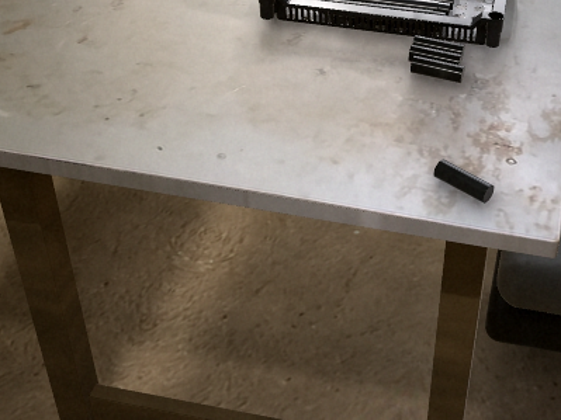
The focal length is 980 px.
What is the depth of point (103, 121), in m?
0.898
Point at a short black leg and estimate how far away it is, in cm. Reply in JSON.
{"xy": [452, 75], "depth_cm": 97.2}
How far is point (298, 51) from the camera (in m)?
1.011
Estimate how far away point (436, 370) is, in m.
1.044
